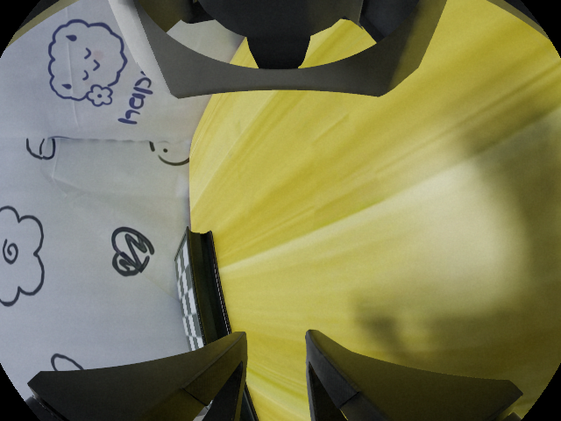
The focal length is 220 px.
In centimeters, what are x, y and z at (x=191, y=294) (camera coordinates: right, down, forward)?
(-12.8, 12.1, 28.4)

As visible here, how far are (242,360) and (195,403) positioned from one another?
42mm

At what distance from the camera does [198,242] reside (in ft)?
1.017

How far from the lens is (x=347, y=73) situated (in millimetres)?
14

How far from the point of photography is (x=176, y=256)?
389mm

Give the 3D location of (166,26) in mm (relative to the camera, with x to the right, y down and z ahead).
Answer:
(-17, -27, 21)

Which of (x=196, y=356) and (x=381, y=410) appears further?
(x=196, y=356)

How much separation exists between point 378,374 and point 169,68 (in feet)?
0.181

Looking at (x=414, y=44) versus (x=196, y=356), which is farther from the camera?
(x=196, y=356)

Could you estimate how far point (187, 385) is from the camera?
1.09 inches

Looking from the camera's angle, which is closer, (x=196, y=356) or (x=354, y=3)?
(x=354, y=3)

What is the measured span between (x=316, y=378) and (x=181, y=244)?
1.082ft

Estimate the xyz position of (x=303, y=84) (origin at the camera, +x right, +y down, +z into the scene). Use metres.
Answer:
(0.002, -0.010, 0.016)

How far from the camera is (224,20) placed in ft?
0.050

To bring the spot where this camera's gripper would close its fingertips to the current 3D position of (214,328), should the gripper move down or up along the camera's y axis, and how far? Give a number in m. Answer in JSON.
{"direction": "down", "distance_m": 0.103}

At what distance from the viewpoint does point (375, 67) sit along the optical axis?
1.4cm

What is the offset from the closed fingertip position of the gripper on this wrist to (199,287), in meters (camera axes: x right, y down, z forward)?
(-0.110, 0.049, 0.195)

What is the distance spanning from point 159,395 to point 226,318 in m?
0.281

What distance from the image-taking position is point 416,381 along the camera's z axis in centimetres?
2.5

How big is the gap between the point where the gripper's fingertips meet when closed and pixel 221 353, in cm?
4.0

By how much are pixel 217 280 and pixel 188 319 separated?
0.369 ft

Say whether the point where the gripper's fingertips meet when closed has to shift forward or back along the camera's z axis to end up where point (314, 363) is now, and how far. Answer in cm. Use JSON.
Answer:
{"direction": "back", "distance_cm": 2.4}

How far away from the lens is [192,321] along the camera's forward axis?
0.951ft

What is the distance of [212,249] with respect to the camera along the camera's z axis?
0.312m
